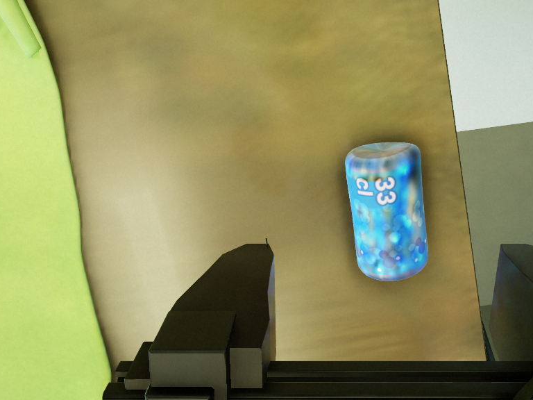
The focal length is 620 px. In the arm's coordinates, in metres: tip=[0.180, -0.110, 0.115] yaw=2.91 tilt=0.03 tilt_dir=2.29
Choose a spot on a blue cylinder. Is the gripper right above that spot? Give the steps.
Blue cylinder: at (393, 242)
Where the gripper would land: (366, 234)
Error right in the picture ≈ 0.008 m
Error up in the picture ≈ -0.001 m
Picture right, in the arm's axes = (cos(yaw), sin(yaw)) = (cos(2.91), sin(2.91)) = (-0.973, 0.230)
Picture up, in the arm's axes = (-sin(yaw), cos(yaw)) = (-0.230, -0.973)
Move = error right × picture right + error up × picture up = 0.008 × (-0.973, 0.230) + (-0.001) × (-0.230, -0.973) = (-0.008, 0.003) m
Goal = tip + move = (0.180, -0.110) + (-0.008, 0.003) = (0.172, -0.107) m
Length of the move = √((-0.008)² + 0.003²) = 0.009 m
Lined up (within 0.02 m)? 0.009 < 0.02, so yes
